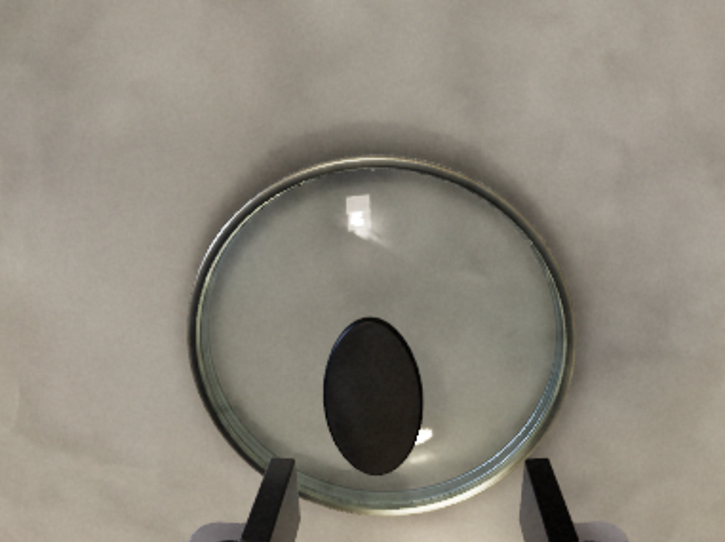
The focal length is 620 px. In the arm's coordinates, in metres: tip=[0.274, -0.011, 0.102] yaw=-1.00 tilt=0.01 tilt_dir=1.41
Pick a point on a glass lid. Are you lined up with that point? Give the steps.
Glass lid: pixel (450, 305)
Going straight down, the gripper lands at: (409, 409)
Offset right in the picture ≈ 0.015 m
Offset up in the picture ≈ 0.029 m
Picture right, in the arm's axes = (cos(yaw), sin(yaw)) = (cos(-1.00), sin(-1.00)) = (0.540, -0.841)
Picture up, in the arm's axes = (-sin(yaw), cos(yaw)) = (0.841, 0.540)
Move = offset right × picture right + offset up × picture up = 0.015 × (0.540, -0.841) + 0.029 × (0.841, 0.540) = (0.032, 0.003) m
Goal = tip + move = (0.274, -0.011) + (0.032, 0.003) = (0.306, -0.008) m
Distance to move = √(0.032² + 0.003²) = 0.032 m
Lined up (within 0.02 m)? 0.032 ≥ 0.02, so no
